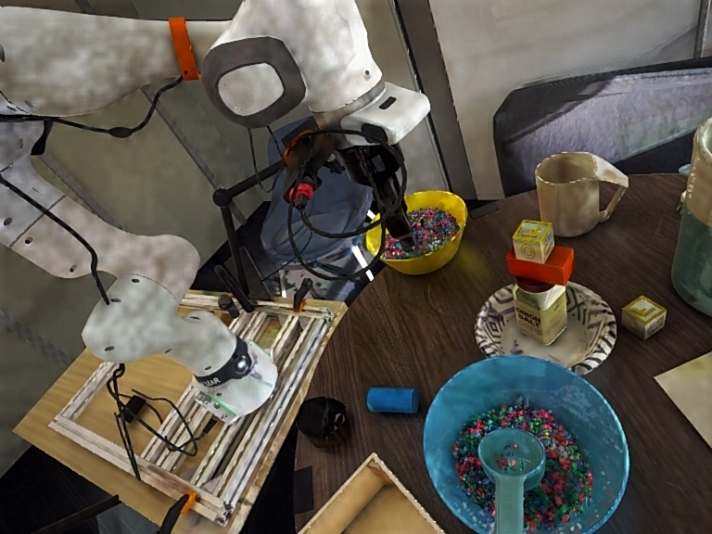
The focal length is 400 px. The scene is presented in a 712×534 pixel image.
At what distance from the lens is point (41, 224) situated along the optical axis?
571 mm

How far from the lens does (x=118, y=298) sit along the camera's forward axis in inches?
24.97

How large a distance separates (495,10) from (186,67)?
1608 millimetres

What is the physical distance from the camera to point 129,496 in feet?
2.959

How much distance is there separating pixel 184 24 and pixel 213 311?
0.944 metres

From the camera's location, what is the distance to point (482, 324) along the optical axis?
499 millimetres

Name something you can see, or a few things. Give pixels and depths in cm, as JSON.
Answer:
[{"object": "blue bowl", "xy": [592, 436], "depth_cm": 37.6}, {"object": "teal scoop", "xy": [510, 509], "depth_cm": 33.1}, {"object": "beige mug", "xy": [559, 205], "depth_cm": 55.7}, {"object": "yellow bowl", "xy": [426, 260], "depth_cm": 60.9}]

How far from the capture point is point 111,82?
45.8cm

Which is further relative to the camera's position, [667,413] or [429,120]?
[429,120]

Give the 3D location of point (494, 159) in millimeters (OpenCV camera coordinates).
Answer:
(752, -581, 2148)

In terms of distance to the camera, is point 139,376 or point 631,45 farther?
point 631,45

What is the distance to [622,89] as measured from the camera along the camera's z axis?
4.487 ft

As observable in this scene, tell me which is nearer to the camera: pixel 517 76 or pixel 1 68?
pixel 1 68

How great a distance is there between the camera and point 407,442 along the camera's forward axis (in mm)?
475

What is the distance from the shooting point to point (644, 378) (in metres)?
0.422

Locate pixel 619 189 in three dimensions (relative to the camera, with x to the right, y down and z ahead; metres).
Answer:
(0.364, -0.107, 0.547)

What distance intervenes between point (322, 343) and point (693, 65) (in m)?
1.484

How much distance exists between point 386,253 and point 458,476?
0.365 metres
